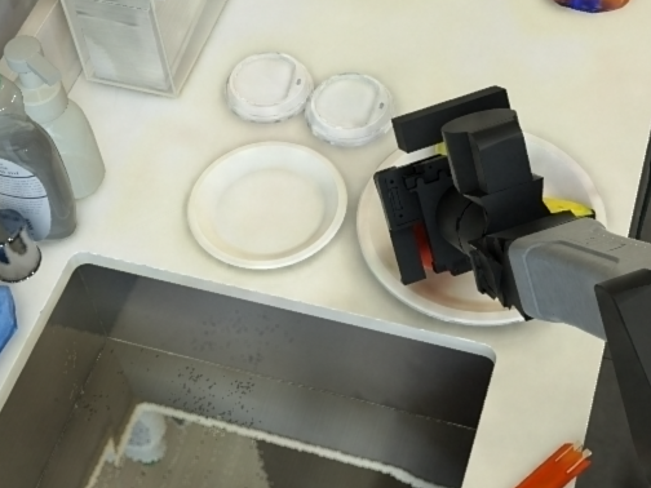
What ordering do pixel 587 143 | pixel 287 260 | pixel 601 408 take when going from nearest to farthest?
pixel 287 260 < pixel 587 143 < pixel 601 408

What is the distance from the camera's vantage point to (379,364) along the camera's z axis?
117.4cm

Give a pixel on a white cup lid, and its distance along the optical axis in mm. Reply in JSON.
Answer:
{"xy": [258, 89], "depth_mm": 1256}

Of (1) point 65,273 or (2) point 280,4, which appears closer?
(1) point 65,273

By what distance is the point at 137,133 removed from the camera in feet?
4.103

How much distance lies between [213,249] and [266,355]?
0.146 metres

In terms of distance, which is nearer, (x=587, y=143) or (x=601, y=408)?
(x=587, y=143)

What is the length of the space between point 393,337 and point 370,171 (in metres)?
0.175

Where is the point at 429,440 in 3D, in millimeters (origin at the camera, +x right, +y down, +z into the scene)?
(102, 194, 1215)

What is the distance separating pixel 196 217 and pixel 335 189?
134 mm

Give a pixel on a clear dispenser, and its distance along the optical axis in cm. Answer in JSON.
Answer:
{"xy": [182, 23], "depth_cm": 124.7}

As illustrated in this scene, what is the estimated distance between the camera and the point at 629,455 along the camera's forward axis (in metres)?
1.944

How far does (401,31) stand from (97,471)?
1.810ft

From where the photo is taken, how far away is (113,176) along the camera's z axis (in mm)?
1220

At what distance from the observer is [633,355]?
0.623 meters

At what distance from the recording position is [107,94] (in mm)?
1285

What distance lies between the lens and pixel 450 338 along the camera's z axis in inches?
42.94

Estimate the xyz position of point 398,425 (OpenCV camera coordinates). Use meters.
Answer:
(0.072, 0.180, 1.227)

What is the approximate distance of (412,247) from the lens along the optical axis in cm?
103.6
